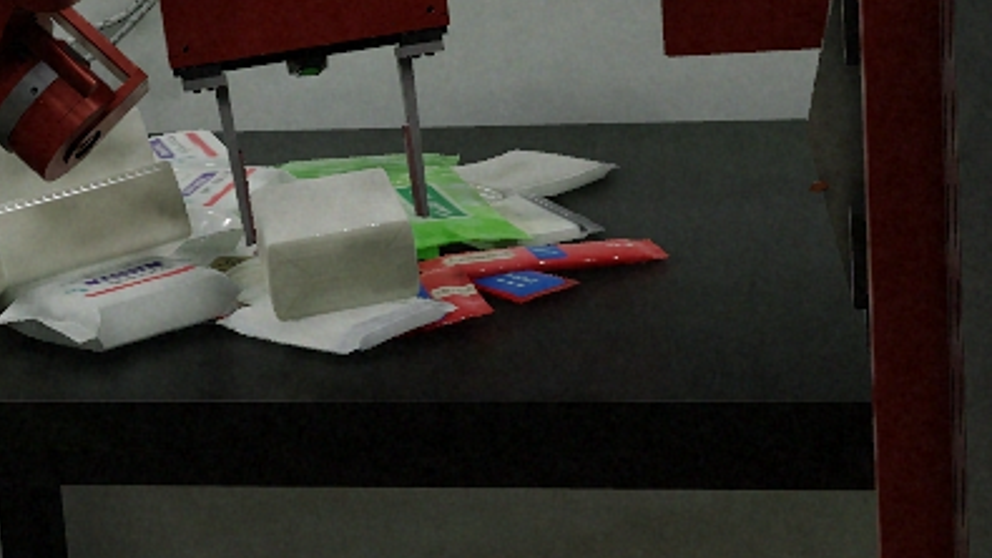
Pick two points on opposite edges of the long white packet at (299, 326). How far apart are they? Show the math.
Real size ≈ 11.6 cm
Opposite edges: (228, 328), (421, 324)
Size in pixels = sqrt((421 - 228)^2 + (328 - 324)^2) = 193 px
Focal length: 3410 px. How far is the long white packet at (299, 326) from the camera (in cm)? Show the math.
Depth = focal length * real size / size in pixels = 3410 * 11.6 / 193 = 205.0 cm
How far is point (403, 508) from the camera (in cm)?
251.8
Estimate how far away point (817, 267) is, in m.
2.017
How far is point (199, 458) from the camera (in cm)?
196.0
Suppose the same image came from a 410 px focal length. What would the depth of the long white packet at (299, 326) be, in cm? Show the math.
Depth = focal length * real size / size in pixels = 410 * 11.6 / 193 = 24.6 cm
